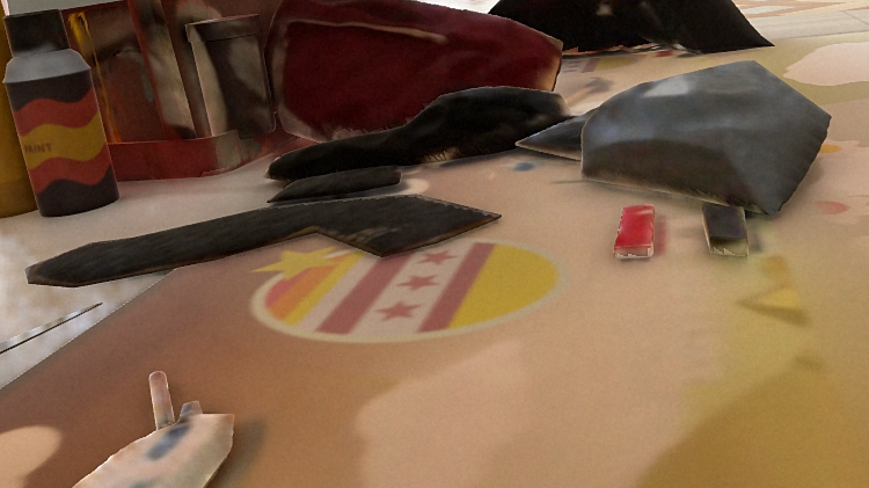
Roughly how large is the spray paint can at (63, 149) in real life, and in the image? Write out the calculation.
Real span ≈ 13.0 cm
Edge pixels: (41, 53), (79, 213)
Apparent span = √((79 − 41)² + (213 − 53)²) = 164 px
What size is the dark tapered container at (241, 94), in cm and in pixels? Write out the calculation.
Real span ≈ 11.0 cm
Edge pixels: (221, 17), (243, 138)
Apparent span = √((243 − 221)² + (138 − 17)²) = 123 px
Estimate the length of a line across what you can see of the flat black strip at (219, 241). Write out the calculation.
Real span ≈ 30.6 cm
Edge pixels: (47, 259), (499, 214)
Apparent span = √((499 − 47)² + (259 − 214)²) = 454 px
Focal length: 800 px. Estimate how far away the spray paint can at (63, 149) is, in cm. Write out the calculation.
Distance from the camera = focal length × real span / apparent span = 800 × 13.0 / 164 = 63.4 cm
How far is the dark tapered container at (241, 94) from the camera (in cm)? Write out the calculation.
Distance from the camera = focal length × real span / apparent span = 800 × 11.0 / 123 = 71.5 cm
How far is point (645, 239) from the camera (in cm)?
41.2
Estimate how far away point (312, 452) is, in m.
0.28
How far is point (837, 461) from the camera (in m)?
0.24
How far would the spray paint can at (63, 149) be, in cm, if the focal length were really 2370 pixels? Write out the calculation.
Distance from the camera = focal length × real span / apparent span = 2370 × 13.0 / 164 = 187.9 cm
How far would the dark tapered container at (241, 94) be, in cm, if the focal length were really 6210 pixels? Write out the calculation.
Distance from the camera = focal length × real span / apparent span = 6210 × 11.0 / 123 = 555.4 cm
